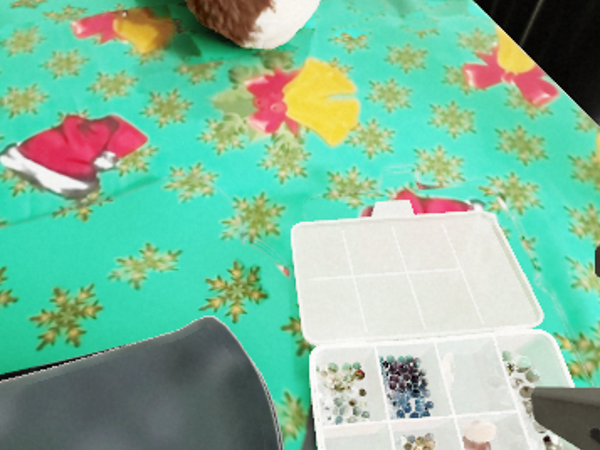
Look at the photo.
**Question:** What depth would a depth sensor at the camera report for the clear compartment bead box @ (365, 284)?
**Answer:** approx. 24.3 centimeters

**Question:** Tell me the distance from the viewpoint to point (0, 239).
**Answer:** approx. 26.6 centimeters

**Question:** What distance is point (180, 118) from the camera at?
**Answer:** approx. 36.1 centimeters

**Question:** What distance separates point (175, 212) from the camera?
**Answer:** approx. 29.4 centimeters

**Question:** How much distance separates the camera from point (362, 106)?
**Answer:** approx. 38.8 centimeters

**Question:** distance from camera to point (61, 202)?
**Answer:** approx. 29.1 centimeters

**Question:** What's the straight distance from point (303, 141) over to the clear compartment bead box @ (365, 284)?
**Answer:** approx. 15.4 centimeters

